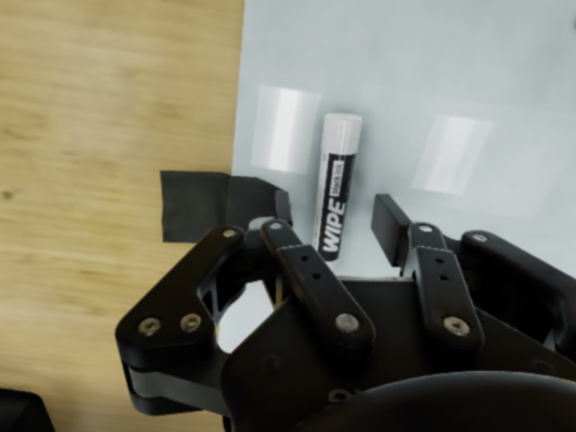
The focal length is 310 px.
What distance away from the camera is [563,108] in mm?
165

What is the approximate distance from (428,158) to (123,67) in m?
0.17

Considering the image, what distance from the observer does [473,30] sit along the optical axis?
0.482 feet

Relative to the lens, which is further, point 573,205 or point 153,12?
point 573,205

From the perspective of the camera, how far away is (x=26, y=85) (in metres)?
0.15

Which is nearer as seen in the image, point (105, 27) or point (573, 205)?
point (105, 27)

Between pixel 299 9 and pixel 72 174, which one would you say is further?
pixel 72 174

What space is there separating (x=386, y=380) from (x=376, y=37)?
5.67 inches

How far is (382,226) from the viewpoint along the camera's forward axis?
0.16m

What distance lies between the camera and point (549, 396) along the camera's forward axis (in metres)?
0.04

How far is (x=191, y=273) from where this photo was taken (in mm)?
97

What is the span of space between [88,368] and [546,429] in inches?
11.76

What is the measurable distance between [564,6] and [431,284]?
154 mm

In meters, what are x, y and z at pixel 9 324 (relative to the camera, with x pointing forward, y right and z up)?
(0.227, -0.204, -0.078)

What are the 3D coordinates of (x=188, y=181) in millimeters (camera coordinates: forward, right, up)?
(179, -58, 21)

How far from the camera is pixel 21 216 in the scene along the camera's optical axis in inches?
7.39

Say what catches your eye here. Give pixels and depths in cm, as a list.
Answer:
- marker (327, 242): 17.7 cm

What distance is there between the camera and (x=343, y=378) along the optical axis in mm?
71
